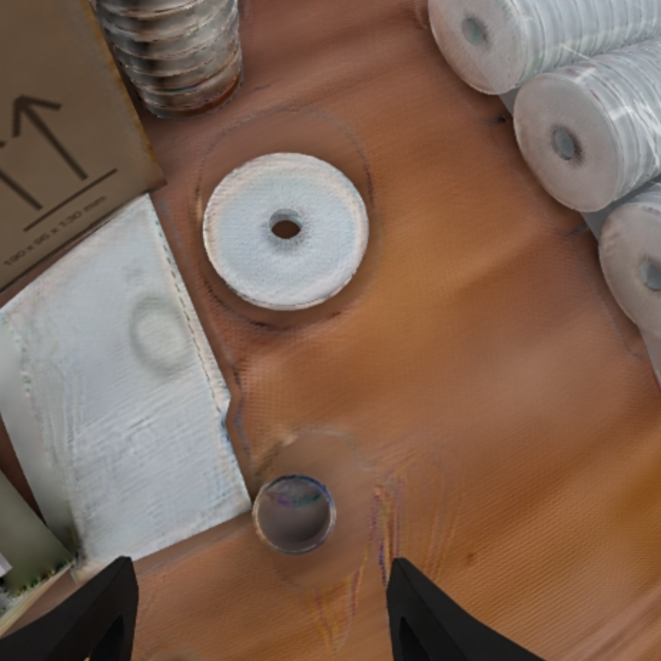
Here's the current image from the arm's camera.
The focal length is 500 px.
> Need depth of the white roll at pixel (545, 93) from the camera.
6.2 inches
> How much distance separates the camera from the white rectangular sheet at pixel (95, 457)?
6.2 inches
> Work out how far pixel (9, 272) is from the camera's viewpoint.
6.2 inches
